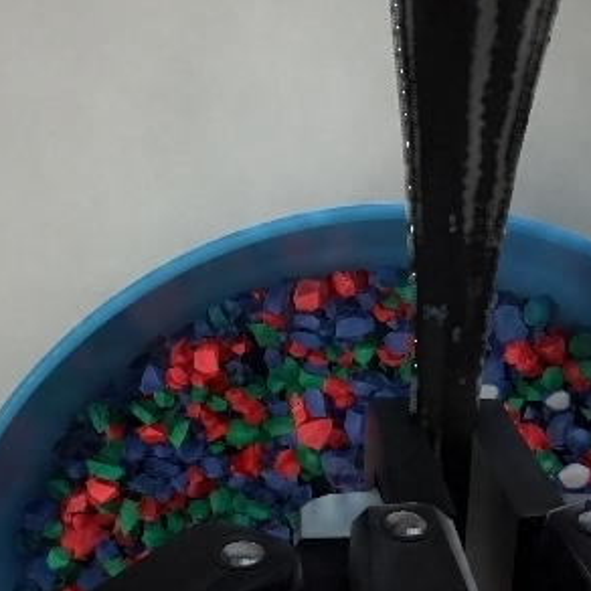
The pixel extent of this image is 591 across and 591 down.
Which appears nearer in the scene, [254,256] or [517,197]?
[254,256]

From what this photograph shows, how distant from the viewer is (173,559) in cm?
11.4

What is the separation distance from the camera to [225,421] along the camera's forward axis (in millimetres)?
237

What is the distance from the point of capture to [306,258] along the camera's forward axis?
0.700 feet

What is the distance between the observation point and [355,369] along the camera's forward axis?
0.23 m

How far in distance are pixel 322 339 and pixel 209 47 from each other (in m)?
0.07

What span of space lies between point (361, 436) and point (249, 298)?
37 mm

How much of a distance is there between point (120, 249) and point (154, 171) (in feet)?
0.07

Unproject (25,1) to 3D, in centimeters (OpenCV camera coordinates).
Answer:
(-6.1, -6.7, 25.0)

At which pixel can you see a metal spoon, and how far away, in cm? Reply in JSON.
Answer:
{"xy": [464, 1], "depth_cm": 13.6}

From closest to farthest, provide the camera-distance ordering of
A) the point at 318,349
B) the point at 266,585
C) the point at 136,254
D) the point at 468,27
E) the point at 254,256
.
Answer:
the point at 266,585 → the point at 468,27 → the point at 254,256 → the point at 318,349 → the point at 136,254

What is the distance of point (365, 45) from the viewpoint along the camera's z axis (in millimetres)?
257

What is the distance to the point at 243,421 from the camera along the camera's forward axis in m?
0.24

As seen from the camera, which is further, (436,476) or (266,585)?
(436,476)

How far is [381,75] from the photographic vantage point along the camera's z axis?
0.26 meters

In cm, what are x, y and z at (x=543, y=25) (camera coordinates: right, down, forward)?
(3.1, -3.4, 13.8)

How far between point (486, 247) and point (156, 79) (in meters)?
0.13

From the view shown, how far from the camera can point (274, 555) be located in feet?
0.38
